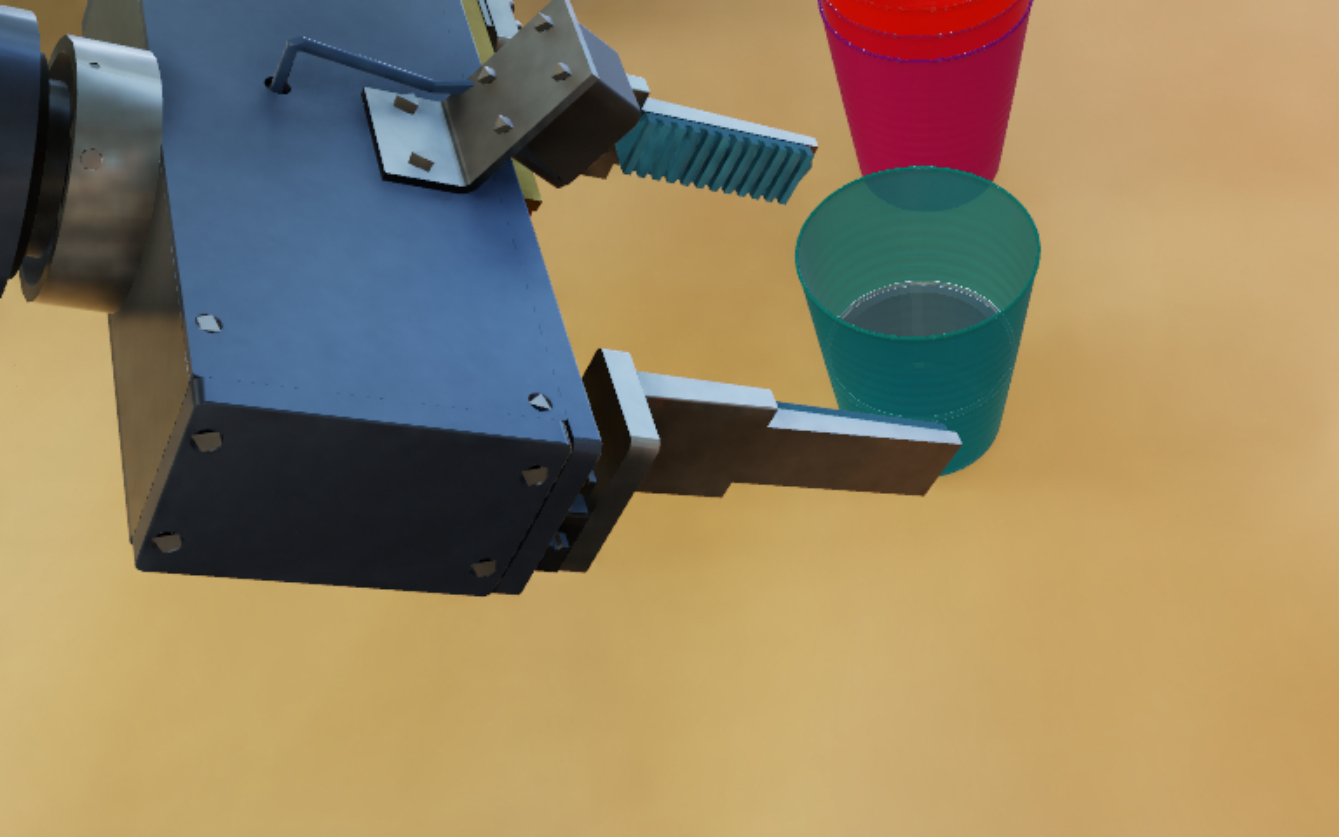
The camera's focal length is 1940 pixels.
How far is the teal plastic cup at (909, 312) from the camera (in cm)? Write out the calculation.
Actual span: about 7.0 cm
Edges: (802, 287), (1021, 339)
Span in the image = sqrt((1021 - 802)^2 + (339 - 287)^2) = 225 px
Distance from the camera = focal length * actual span / span in the image = 1940 * 7.0 / 225 = 60.4 cm
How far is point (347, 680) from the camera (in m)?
0.616
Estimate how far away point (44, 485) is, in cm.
68.6
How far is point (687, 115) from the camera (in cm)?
46.5
